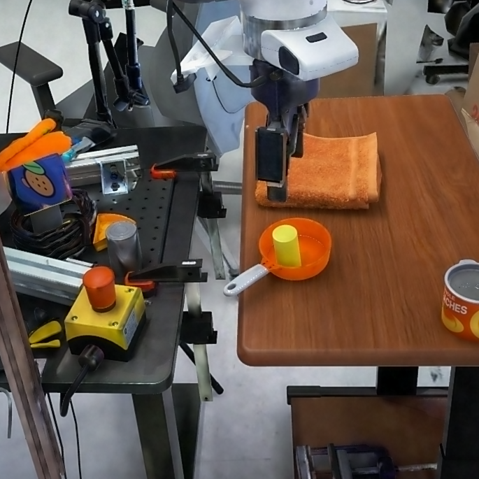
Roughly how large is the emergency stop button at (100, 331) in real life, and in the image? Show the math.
Physical span ~ 10.3 cm
Edges: (87, 363), (120, 285)
Span in pixels = sqrt((120 - 87)**2 + (363 - 285)**2) = 85 px
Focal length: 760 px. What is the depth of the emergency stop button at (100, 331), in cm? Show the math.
Distance = focal length * physical span / span in pixels = 760 * 10.3 / 85 = 92.1 cm
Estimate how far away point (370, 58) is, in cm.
253.9
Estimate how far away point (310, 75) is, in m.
0.718
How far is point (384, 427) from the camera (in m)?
1.547
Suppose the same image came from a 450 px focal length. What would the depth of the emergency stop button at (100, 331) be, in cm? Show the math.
Distance = focal length * physical span / span in pixels = 450 * 10.3 / 85 = 54.5 cm
